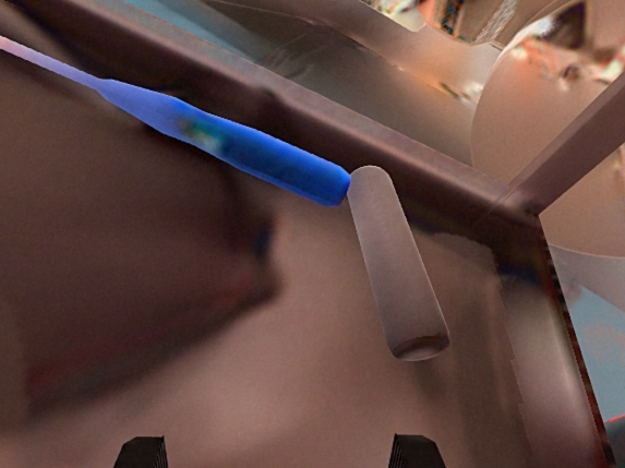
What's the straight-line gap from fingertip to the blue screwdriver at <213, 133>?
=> 215 mm
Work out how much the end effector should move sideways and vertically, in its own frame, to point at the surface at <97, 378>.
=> 77 mm left / 41 mm down
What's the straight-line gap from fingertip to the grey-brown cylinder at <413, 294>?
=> 146 mm
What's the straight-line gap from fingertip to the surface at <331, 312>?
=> 143 mm
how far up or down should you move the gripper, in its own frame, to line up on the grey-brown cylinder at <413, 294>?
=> 35 mm down
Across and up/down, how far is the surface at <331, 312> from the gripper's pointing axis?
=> 30 mm right / 53 mm down
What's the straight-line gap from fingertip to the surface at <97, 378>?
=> 109 mm
